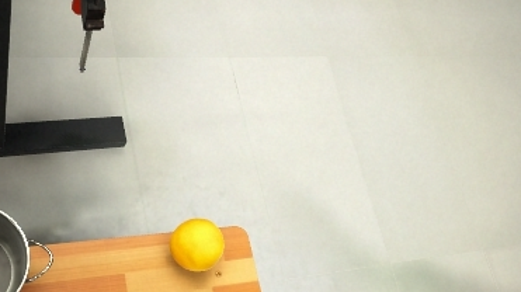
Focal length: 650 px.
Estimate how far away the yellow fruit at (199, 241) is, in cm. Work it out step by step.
Real size ~ 6.5 cm
Edges: (178, 263), (216, 225)
Apparent size = sqrt((216 - 178)**2 + (263 - 225)**2) = 54 px
Depth = focal length * real size / apparent size = 650 * 6.5 / 54 = 78.2 cm
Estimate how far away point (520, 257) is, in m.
1.76
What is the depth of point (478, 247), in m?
1.73
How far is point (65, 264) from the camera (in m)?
0.78
